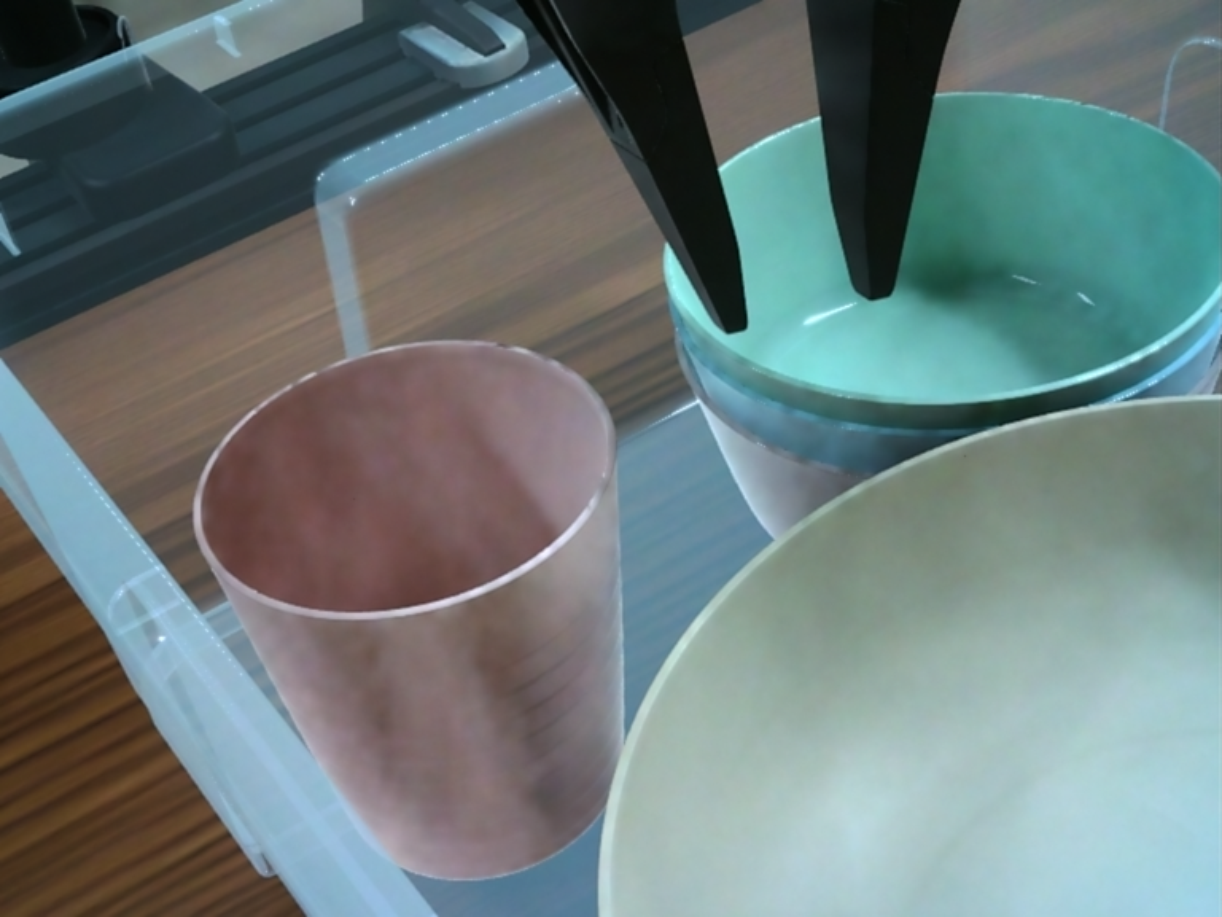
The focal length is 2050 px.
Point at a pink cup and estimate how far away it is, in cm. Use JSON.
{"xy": [457, 561], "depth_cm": 42.1}
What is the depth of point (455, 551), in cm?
42.0
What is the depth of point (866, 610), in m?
0.377
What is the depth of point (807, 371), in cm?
47.3
